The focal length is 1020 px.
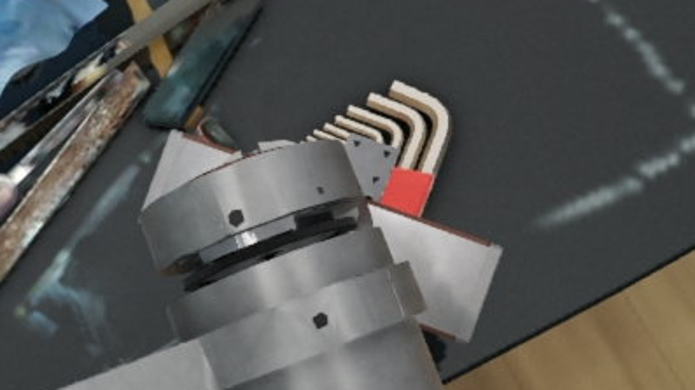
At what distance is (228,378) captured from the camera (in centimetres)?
25.7

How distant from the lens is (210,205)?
26.2cm

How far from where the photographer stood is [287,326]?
0.828 feet

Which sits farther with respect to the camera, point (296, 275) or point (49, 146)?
point (49, 146)

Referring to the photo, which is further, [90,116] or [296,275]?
[90,116]

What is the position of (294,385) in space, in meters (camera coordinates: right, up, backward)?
(-0.013, -0.048, -0.254)

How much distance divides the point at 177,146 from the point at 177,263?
174 millimetres

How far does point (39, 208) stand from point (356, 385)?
424mm

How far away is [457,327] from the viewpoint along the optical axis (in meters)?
0.42

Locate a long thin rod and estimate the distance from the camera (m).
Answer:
(168, 20), 0.655 m

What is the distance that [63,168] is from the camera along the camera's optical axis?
25.15 inches

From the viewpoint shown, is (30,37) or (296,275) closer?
(296,275)

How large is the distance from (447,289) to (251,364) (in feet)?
0.59

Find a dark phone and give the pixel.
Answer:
[195, 77]

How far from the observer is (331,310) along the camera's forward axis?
255mm

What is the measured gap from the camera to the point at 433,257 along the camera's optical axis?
425 mm

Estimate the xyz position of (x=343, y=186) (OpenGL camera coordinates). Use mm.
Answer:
(-1, 2, -276)

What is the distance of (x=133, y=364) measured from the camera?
10.06 inches

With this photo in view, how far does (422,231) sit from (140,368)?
0.19 metres
